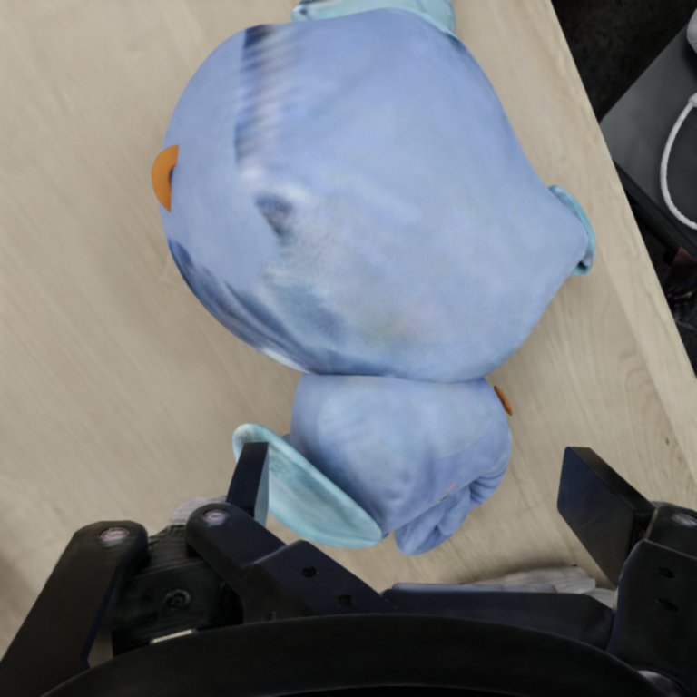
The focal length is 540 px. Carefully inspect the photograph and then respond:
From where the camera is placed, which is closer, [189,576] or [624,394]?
[189,576]

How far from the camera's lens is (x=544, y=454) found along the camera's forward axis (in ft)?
1.04

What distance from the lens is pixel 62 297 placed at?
0.920ft

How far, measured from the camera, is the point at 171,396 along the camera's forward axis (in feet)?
0.97

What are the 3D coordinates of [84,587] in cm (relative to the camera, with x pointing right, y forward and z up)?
(-4.3, 8.8, -3.9)

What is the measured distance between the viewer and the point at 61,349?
11.32 inches

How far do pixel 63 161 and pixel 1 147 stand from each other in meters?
0.03

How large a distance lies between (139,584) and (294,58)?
0.15m

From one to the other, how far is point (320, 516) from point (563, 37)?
249 millimetres

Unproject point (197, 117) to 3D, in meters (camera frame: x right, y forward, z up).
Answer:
(-0.047, 0.169, 0.073)

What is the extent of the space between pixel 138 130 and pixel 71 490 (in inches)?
7.92

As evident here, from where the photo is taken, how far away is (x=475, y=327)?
18.6cm

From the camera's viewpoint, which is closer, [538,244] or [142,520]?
[538,244]

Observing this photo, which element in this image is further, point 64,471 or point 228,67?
point 64,471

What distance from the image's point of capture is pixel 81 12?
248mm

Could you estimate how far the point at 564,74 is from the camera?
0.867 ft

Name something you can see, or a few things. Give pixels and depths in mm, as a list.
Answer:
- blue plush elephant [275, 191]: 154 mm

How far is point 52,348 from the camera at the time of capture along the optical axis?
0.942 feet
